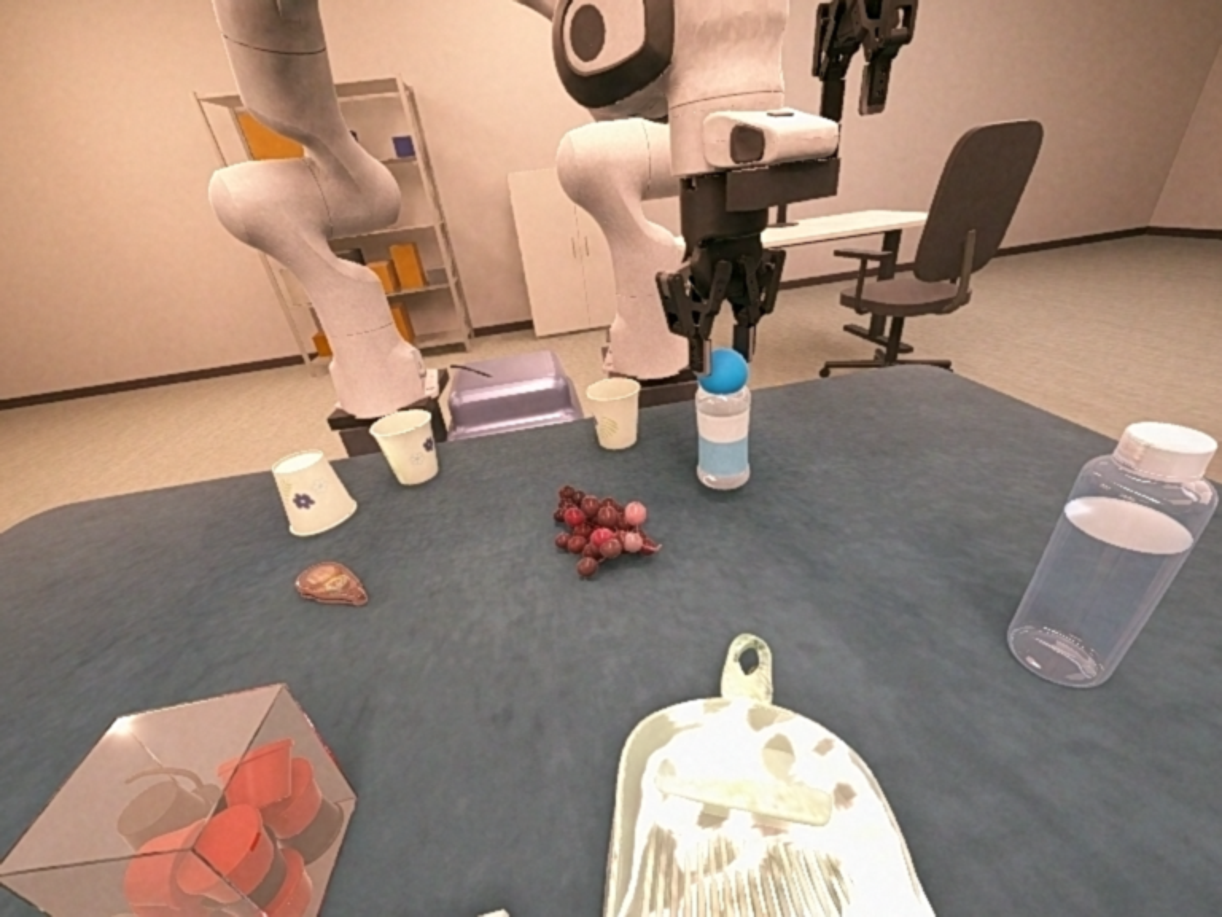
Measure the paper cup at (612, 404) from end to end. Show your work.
Actual size ~ 10.2 cm
Edge pixels: (612, 378), (612, 448)
Size in pixels = 448 - 378 = 70 px
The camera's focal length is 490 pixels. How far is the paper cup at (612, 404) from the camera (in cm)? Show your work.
Distance from the camera = focal length * actual size / size in pixels = 490 * 10.2 / 70 = 71.4 cm
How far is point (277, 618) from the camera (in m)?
0.464
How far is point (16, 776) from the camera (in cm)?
35.3
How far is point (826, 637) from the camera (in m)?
0.382
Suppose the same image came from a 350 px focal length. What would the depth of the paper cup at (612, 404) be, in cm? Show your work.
Distance from the camera = focal length * actual size / size in pixels = 350 * 10.2 / 70 = 51.0 cm
